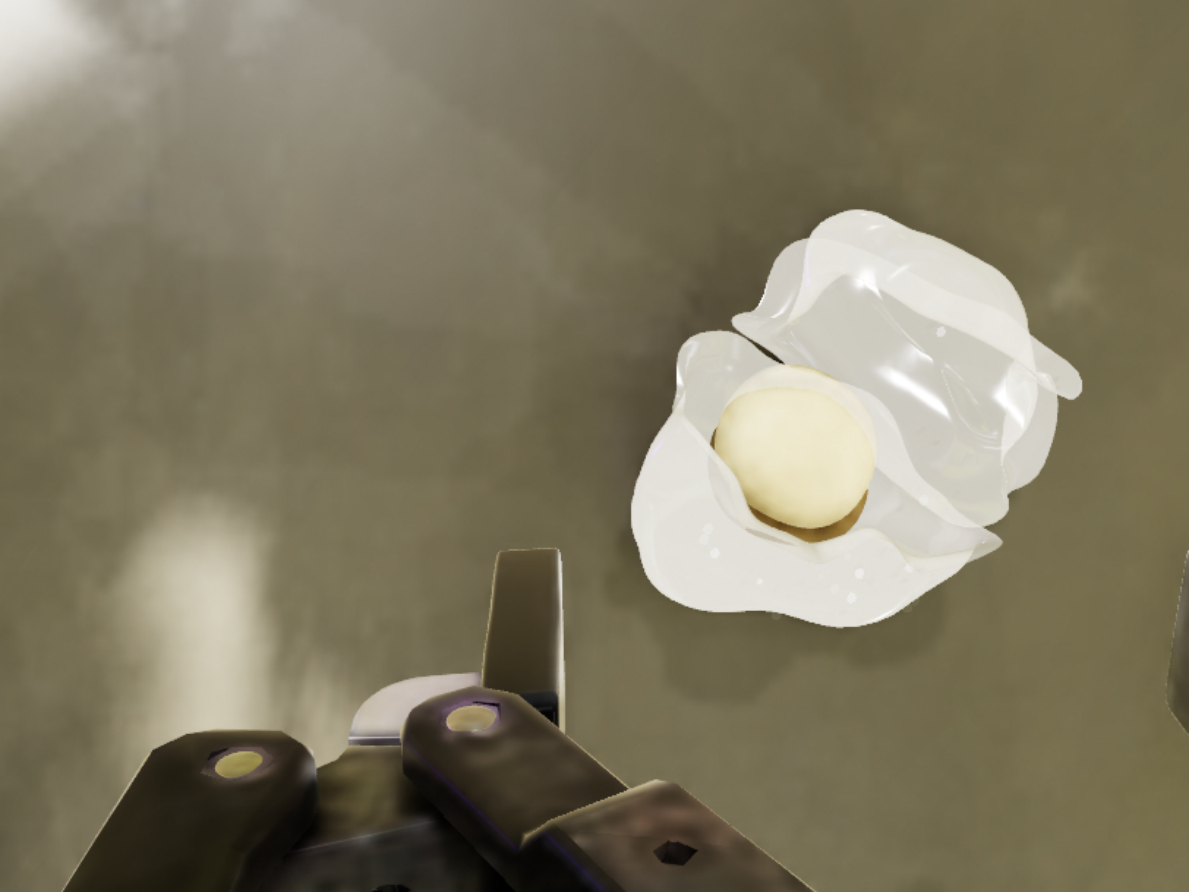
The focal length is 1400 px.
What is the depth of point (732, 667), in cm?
22.3
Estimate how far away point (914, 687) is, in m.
0.226
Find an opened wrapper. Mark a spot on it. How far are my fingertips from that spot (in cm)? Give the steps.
Where the fingertips would meet: pixel (855, 596), depth: about 17.3 cm
Opened wrapper: pixel (964, 327), depth: about 18.8 cm
Forward = object depth - fingertip depth = 18.8 - 17.3 = 1.5 cm
Right of the fingertips: about 1.7 cm
Down from the fingertips: about -3.5 cm
Straight-line distance = sqrt(forward^2 + right^2 + down^2) = sqrt(1.5^2 + 1.7^2 + (-3.5)^2) = 4.2 cm
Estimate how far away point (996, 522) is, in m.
0.215
